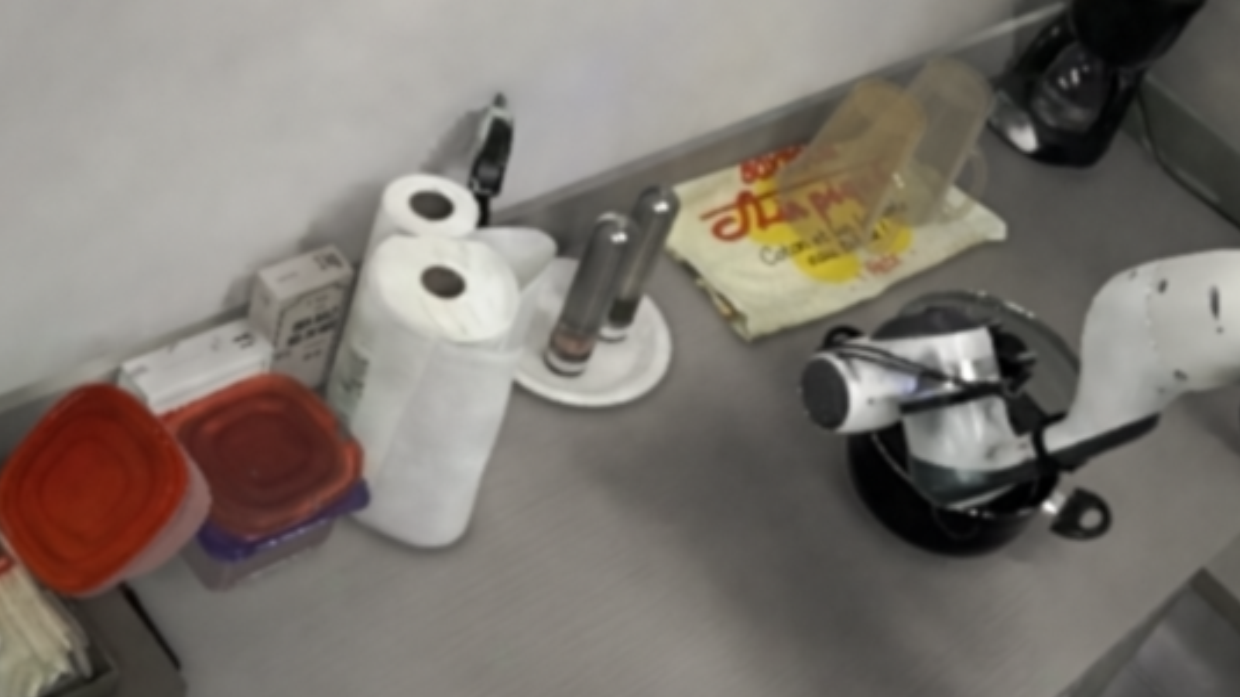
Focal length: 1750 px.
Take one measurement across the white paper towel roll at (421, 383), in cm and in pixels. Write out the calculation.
True size: about 30.4 cm
Edge pixels: (377, 531), (464, 241)
Size in pixels = sqrt((464 - 377)^2 + (531 - 241)^2) = 303 px
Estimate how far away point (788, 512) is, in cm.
191.7
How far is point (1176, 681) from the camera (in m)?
2.224
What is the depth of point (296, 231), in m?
1.699
